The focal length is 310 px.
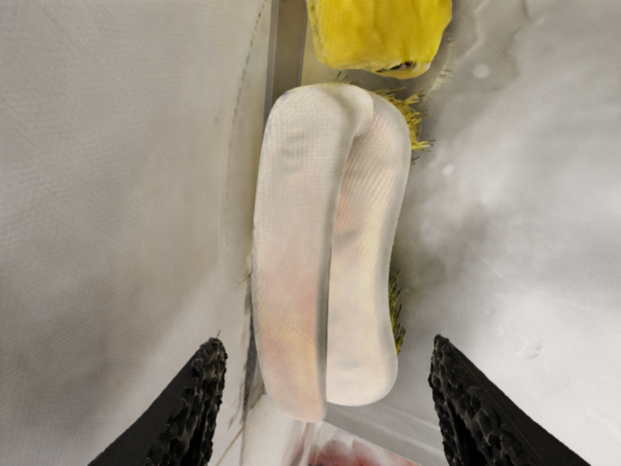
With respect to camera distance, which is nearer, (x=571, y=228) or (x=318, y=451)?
(x=571, y=228)

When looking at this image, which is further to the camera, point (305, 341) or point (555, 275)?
point (555, 275)

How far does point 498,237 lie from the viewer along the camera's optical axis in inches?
5.65

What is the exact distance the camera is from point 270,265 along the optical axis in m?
0.099

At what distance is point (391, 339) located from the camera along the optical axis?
134 mm

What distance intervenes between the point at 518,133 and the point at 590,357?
10.9 cm

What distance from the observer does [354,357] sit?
0.143m

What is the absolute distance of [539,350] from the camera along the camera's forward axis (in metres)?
0.152

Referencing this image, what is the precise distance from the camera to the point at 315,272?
0.095 meters

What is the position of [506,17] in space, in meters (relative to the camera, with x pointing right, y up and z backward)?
(0.075, 0.082, -0.120)

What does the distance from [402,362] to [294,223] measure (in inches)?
5.16

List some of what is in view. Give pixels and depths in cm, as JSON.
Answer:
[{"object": "white scrub brush", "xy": [324, 218], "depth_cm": 9.3}]

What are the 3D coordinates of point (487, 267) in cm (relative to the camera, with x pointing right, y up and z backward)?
(8.4, -1.6, -14.9)

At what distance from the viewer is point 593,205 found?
0.417 ft

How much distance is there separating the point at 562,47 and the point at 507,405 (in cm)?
12.6

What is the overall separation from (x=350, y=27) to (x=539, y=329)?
0.155 m

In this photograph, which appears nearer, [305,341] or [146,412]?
[146,412]

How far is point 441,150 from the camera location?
141 millimetres
